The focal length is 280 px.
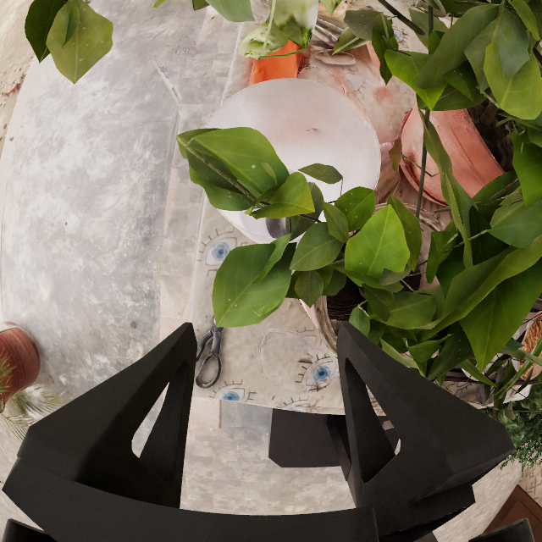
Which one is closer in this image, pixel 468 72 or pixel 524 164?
pixel 468 72

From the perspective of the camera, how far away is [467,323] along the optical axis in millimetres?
151

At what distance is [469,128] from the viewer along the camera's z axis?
0.19m

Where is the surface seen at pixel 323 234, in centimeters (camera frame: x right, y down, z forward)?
(3.2, -2.2, 16.7)

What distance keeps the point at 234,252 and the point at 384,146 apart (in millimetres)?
321

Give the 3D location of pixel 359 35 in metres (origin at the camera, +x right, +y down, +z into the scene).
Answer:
(0.048, -0.128, 0.109)

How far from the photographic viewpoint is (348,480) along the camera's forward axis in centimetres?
67.1

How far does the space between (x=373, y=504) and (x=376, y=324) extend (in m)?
0.14

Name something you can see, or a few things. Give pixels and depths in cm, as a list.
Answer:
- green leafy plant (491, 270): 12.3 cm
- black scissors (209, 336): 42.7 cm
- terracotta pot (18, 367): 101.8 cm

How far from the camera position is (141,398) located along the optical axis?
61 mm

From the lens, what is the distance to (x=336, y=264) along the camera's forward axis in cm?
18.4

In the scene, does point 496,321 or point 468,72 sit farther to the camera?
point 496,321

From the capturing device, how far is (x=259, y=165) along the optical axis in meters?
0.15

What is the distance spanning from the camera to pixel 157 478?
2.43 inches

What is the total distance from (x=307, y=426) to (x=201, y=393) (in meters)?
0.78

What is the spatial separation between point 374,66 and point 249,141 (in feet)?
1.53

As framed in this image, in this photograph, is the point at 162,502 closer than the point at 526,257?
Yes

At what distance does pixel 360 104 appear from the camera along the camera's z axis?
0.41 m
